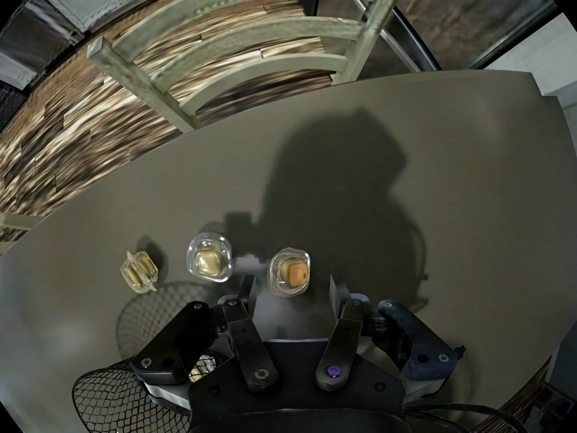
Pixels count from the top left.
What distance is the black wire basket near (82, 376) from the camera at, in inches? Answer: I'd estimate 4 inches.
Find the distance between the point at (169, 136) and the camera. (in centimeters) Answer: 112 centimeters or so.
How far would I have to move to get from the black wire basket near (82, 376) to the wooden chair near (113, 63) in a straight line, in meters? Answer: About 0.35 meters, straight-line.
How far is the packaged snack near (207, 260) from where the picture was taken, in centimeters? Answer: It's 18 centimeters away.
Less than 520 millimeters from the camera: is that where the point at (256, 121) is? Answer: Yes
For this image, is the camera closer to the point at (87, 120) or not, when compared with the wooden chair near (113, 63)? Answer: No
